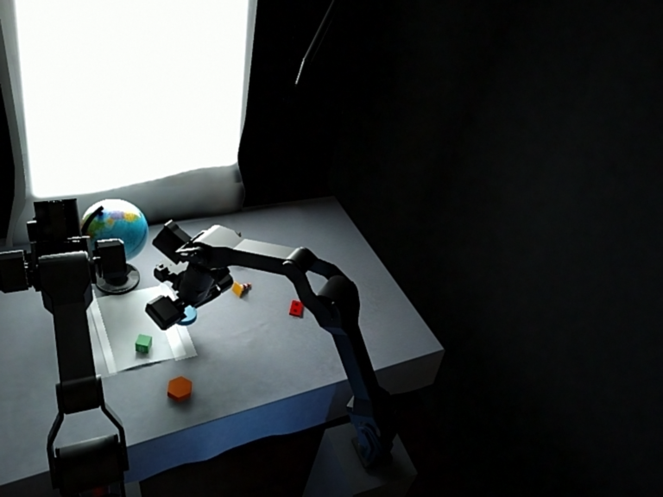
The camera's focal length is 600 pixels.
Query: is pixel column 250, row 305 more distant from the lens than the orange hexagonal block at pixel column 177, row 386
Reply YES or NO.
Result: YES
Query: Pixel column 312, row 57 vs pixel column 72, row 218: is the first one nearer the camera? Reply YES or NO.
Result: NO
Query: Find the distance between pixel column 338, row 443 and the camera.
Result: It's about 1.18 m away.
Query: Report the depth value at pixel column 319, row 32.
Result: Close to 1.21 m.
Query: What's the as-the-crow-flies distance from pixel column 338, row 443 to the orange hexagonal block at pixel column 177, row 386?
Result: That's roughly 0.34 m.
Query: So how far is pixel column 72, row 218 from pixel column 312, row 57?
Result: approx 0.58 m
Query: Now find how far pixel column 250, row 305 is from pixel column 274, row 380.
Result: ~0.21 m
Query: How long would a straight line from pixel column 319, row 32 to pixel column 127, row 315 be?
Result: ~0.72 m
